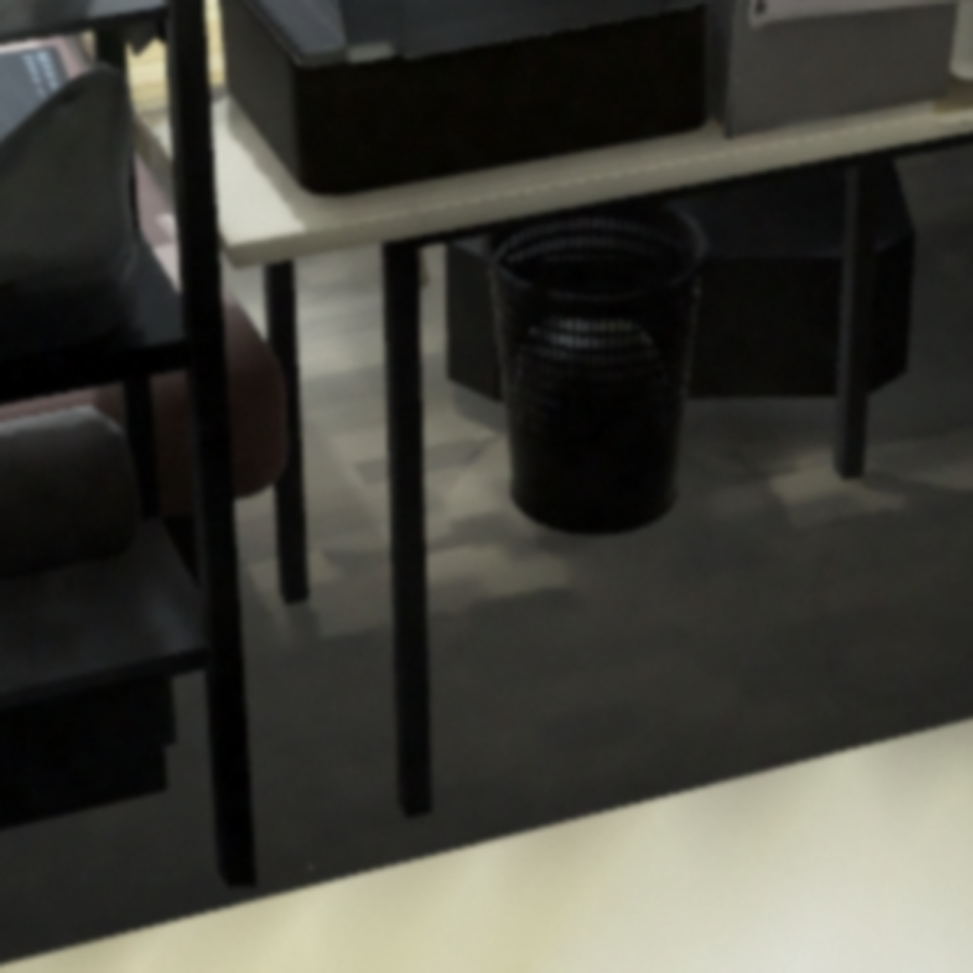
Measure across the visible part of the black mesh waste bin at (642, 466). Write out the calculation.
Physical span ≈ 23.3 cm
Edge pixels: (501, 384), (689, 362)
Apparent span = sqrt((689 - 501)^2 + (384 - 362)^2) = 189 px
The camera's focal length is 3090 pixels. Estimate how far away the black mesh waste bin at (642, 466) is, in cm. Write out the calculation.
Depth = focal length * physical span / apparent span = 3090 * 23.3 / 189 = 380.9 cm
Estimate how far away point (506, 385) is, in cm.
387.5
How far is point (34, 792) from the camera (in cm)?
331.0
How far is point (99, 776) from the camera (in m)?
3.332
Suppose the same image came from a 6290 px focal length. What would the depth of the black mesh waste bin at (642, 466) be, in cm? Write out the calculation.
Depth = focal length * physical span / apparent span = 6290 * 23.3 / 189 = 775.4 cm
